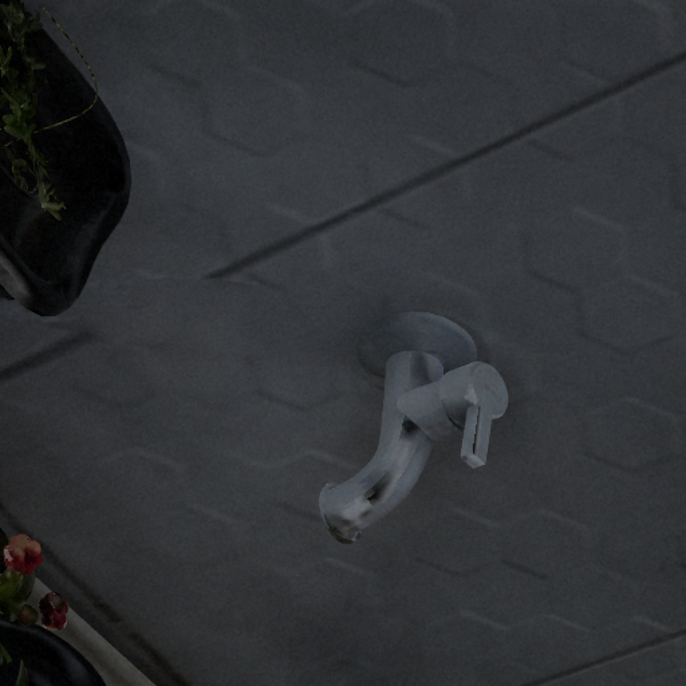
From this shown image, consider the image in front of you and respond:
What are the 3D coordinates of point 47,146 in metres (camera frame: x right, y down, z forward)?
(-0.120, -0.080, 1.038)

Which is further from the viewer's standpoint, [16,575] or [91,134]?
[91,134]

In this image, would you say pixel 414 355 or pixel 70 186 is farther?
pixel 414 355

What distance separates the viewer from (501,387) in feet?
3.723

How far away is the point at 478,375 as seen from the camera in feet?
3.690

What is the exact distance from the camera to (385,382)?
117.1 centimetres

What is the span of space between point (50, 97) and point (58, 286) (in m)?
0.096

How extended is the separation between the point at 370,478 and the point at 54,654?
20.1cm

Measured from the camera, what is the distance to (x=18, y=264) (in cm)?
95.5

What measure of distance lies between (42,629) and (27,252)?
0.274 meters

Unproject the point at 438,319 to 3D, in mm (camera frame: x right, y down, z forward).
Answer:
(44, -11, 1167)

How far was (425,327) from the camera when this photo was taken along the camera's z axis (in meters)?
1.167

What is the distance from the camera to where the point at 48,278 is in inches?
38.87

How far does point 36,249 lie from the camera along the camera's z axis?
1.006 metres

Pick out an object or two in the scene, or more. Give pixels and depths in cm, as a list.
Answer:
- faucet lever (469, 391): 111.8 cm

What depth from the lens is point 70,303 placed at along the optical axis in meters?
0.980

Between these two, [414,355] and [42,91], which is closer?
[42,91]

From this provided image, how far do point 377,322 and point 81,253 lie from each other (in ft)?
0.703
